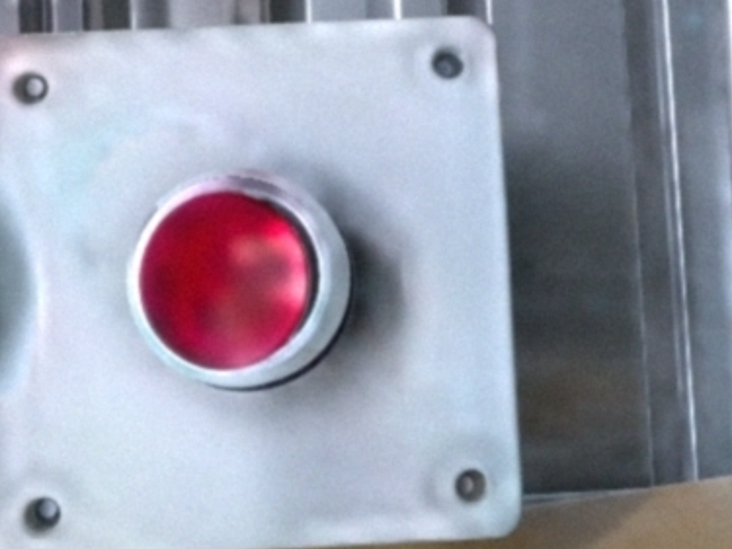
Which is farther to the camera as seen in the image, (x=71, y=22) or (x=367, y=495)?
(x=71, y=22)

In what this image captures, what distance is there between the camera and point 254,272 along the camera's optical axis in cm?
12.1

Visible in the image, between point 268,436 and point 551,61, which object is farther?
point 551,61

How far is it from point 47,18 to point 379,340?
13.4cm

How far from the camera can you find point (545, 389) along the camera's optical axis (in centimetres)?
21.1

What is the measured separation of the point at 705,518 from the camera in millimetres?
148

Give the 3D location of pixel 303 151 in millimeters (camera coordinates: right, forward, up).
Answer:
(-9, 136, 17)

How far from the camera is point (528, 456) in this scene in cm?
21.0

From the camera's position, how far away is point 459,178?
0.439 feet

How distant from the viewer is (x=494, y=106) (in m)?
0.13

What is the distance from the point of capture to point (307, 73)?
0.14 metres

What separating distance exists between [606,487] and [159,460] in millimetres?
112

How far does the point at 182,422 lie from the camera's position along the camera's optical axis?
0.443ft

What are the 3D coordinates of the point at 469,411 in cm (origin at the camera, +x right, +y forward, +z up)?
(1.4, 13.2, -1.9)

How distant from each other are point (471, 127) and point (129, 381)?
2.31 inches

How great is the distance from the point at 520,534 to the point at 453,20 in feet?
0.28

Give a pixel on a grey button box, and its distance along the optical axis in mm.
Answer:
[336,200], 135 mm
